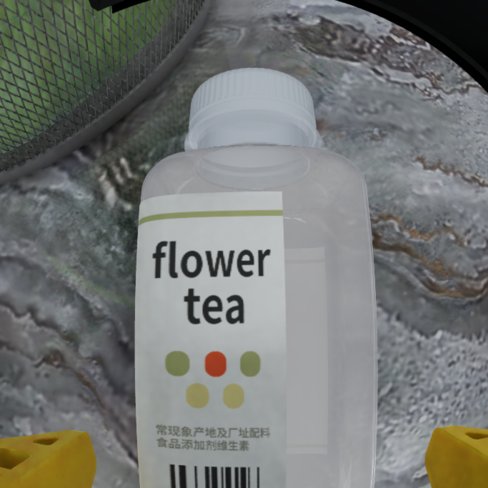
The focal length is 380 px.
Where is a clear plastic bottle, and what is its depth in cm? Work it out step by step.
Position in the image: (246, 346)
Edge pixels: (135, 329), (377, 329)
Span in the image = 377 - 135 = 242 px
Physical span: about 5.3 cm
Distance from the camera = focal length * physical span / span in the image = 380 * 5.3 / 242 = 8.3 cm
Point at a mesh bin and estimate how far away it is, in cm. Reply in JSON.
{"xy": [123, 93], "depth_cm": 14.7}
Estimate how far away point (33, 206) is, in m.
0.144
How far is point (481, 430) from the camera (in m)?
0.080
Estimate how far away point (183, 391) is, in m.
0.075
